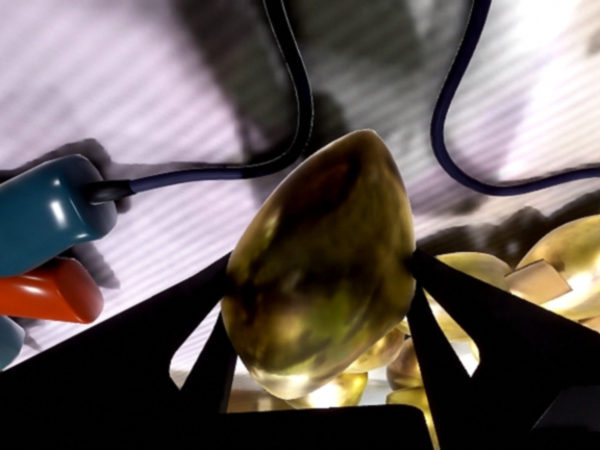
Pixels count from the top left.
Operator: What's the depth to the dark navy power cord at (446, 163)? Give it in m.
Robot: The camera depth at the dark navy power cord at (446, 163) is 0.110 meters.
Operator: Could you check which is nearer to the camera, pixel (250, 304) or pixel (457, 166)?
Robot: Comparing how far pixel (250, 304) and pixel (457, 166) are from the camera, the nearer is pixel (250, 304).
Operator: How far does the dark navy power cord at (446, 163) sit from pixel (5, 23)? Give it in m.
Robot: The real-world distance between pixel (5, 23) and the dark navy power cord at (446, 163) is approximately 0.163 meters.
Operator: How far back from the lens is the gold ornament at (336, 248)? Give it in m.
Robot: The distance from the camera to the gold ornament at (336, 248) is 0.080 meters.
